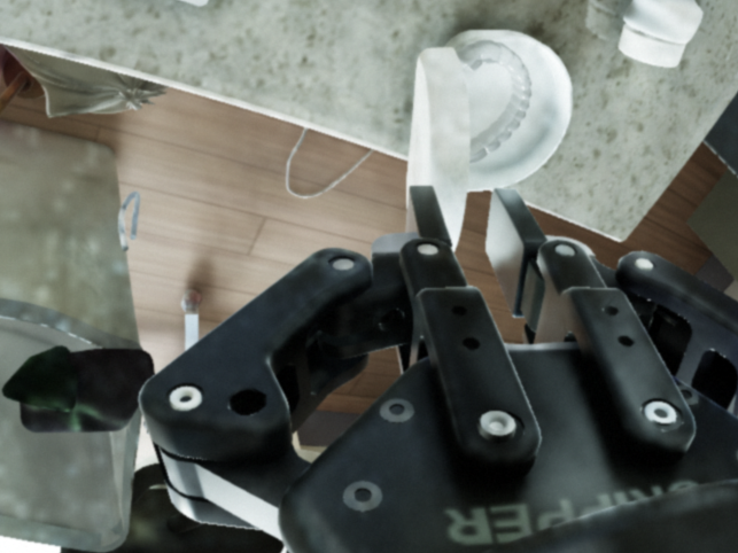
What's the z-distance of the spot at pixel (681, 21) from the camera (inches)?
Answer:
approx. 8.3 inches
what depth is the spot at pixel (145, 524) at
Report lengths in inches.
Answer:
approx. 42.6 inches
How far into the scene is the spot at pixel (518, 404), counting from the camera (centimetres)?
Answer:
approx. 7.7 centimetres
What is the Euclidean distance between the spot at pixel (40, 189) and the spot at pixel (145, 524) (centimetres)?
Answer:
approx. 72.2 centimetres
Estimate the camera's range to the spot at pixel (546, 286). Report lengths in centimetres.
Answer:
approx. 12.0 centimetres
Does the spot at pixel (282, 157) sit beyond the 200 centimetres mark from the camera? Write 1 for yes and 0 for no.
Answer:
0
